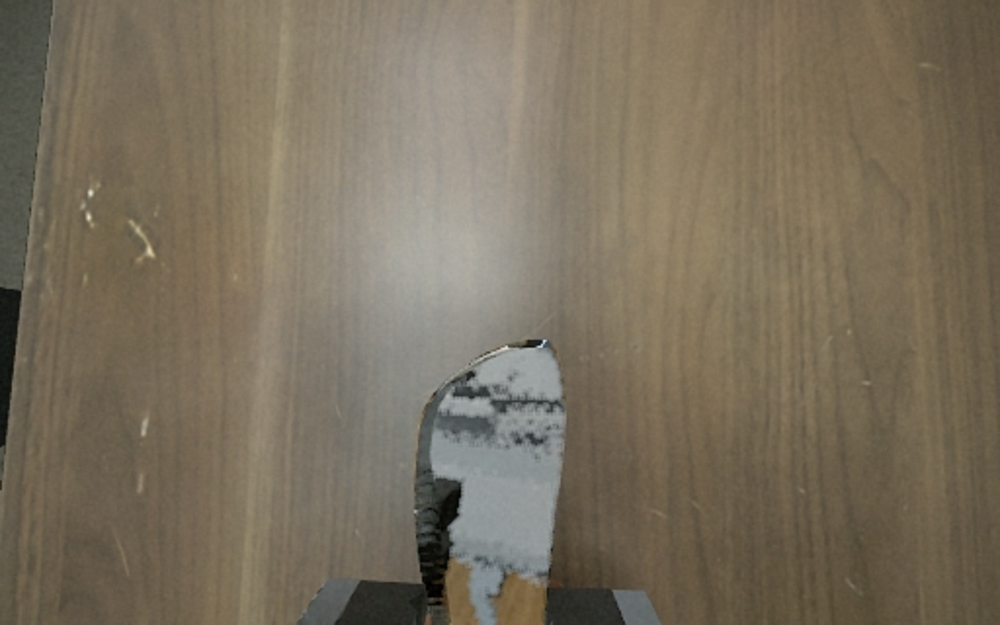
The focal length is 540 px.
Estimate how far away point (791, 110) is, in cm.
24.0
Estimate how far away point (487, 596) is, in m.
0.078
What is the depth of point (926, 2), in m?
0.242
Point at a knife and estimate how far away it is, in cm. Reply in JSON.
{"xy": [483, 416], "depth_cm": 5.1}
